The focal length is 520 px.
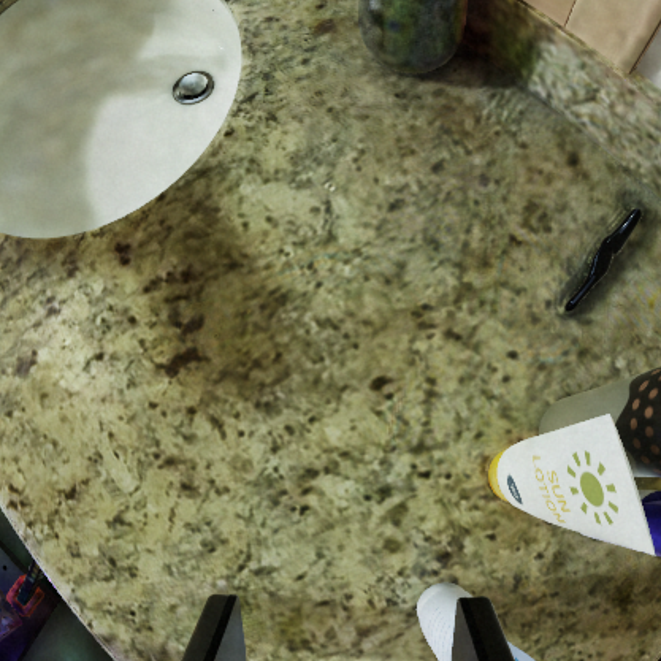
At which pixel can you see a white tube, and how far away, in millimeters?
[601, 484], 181 millimeters

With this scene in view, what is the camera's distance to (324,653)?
296 millimetres

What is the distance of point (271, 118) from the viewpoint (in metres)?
0.390

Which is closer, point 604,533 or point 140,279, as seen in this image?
point 604,533

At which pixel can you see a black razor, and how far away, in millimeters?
(618, 235), 340 millimeters

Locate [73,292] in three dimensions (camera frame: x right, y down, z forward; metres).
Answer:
(-0.197, -0.025, 0.363)

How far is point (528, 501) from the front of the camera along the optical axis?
0.824 feet

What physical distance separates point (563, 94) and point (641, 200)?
4.29 inches

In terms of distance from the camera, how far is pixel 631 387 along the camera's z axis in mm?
205

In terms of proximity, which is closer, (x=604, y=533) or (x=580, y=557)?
(x=604, y=533)

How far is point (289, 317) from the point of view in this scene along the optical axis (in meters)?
0.350

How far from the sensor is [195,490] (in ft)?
1.068

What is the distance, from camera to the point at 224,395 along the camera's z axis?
34.0cm

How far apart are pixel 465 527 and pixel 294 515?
10.9 cm

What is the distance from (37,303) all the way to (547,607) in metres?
0.431

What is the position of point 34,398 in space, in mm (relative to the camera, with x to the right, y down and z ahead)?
(-222, 57, 344)

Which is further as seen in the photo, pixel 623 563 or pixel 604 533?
pixel 623 563

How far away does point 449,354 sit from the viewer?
0.339 m

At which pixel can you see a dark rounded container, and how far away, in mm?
[414, 16], 315 mm

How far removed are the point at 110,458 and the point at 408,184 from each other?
0.961 feet
